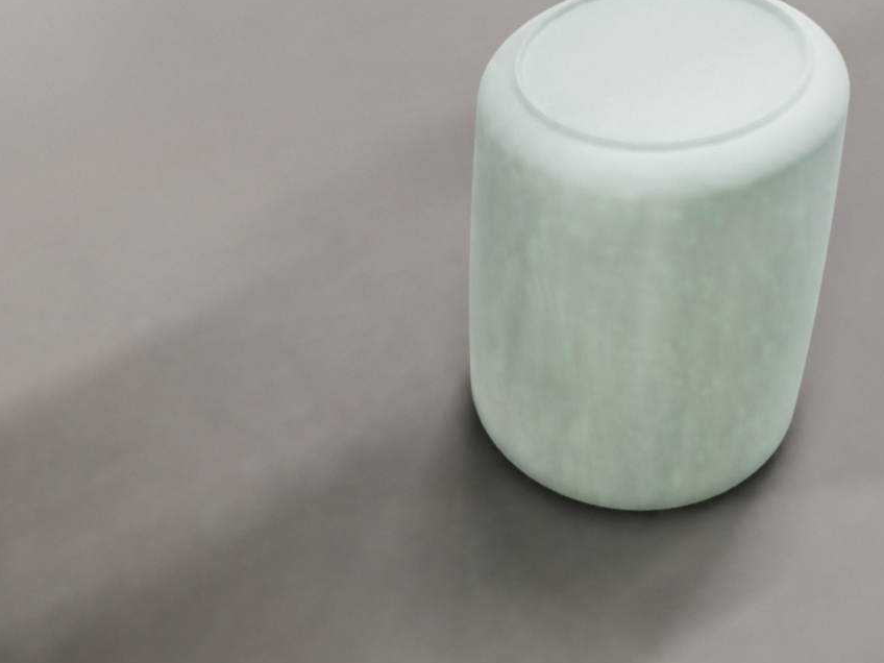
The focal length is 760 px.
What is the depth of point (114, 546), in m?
0.180
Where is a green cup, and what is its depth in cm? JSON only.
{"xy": [680, 246], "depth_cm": 11.2}
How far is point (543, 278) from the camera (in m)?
0.126
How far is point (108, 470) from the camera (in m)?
0.193
